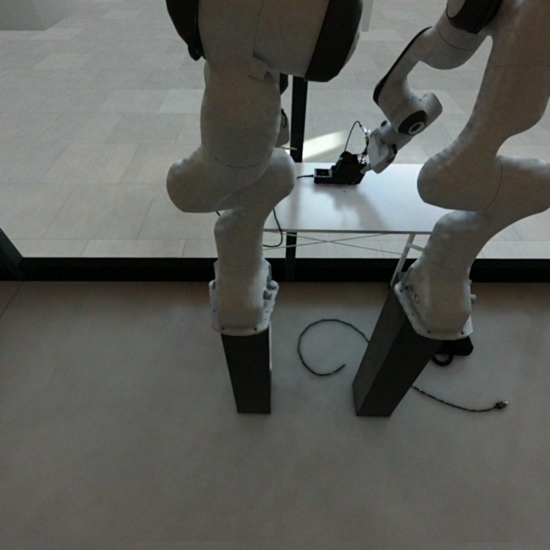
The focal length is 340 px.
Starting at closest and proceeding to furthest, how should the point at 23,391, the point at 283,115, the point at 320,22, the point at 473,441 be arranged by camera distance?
the point at 320,22 < the point at 283,115 < the point at 473,441 < the point at 23,391

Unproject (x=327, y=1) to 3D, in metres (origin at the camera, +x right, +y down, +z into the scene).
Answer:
(0.052, -0.274, 0.344)

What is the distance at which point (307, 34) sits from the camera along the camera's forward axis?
0.35 m

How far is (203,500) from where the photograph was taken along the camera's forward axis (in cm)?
124.8

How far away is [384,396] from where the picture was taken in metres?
1.29

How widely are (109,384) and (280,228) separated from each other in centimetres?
108.7

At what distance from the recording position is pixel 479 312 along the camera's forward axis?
5.911 feet

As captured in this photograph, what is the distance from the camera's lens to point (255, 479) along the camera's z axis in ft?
4.24

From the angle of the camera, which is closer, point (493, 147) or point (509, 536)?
point (493, 147)

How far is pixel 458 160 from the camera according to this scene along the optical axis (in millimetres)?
630

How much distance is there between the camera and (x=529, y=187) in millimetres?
620

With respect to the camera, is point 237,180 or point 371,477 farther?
point 371,477

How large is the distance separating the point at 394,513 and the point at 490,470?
0.42 metres

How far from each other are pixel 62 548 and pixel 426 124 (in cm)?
182.4

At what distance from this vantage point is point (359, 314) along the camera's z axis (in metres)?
1.79

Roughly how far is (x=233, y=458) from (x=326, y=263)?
1.04 meters

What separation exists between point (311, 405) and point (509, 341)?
3.417ft

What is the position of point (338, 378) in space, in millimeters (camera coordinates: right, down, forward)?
(289, 471, 1558)

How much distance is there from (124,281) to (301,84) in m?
1.39

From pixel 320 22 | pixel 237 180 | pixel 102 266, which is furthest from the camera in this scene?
pixel 102 266

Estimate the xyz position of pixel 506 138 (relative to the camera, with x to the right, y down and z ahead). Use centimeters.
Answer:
(40.5, -23.8, 60.2)

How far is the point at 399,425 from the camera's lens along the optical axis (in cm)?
142.3

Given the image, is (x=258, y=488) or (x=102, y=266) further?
(x=102, y=266)
